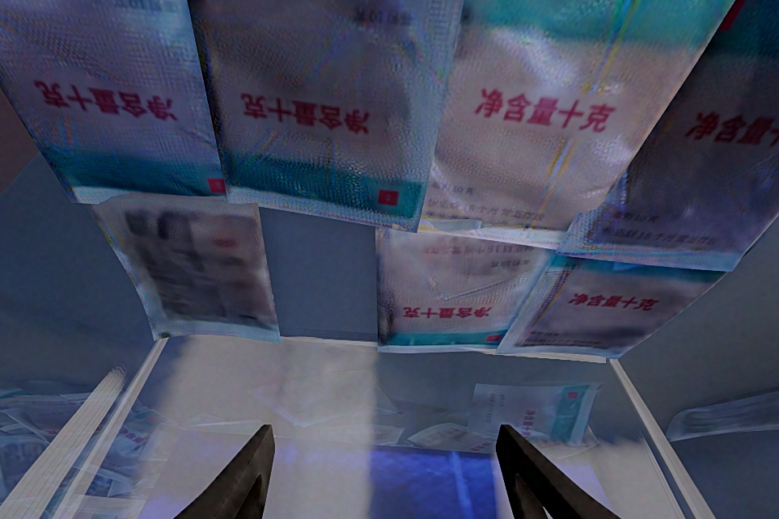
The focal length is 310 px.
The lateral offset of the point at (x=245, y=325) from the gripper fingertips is 8.5 centimeters to the left.
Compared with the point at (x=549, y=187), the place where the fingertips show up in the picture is lower.
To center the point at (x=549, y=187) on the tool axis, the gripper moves 6.5 centimeters to the right and 8.6 centimeters up.
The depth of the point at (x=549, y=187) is 12.2 centimeters.
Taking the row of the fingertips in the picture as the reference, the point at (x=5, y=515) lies below it.
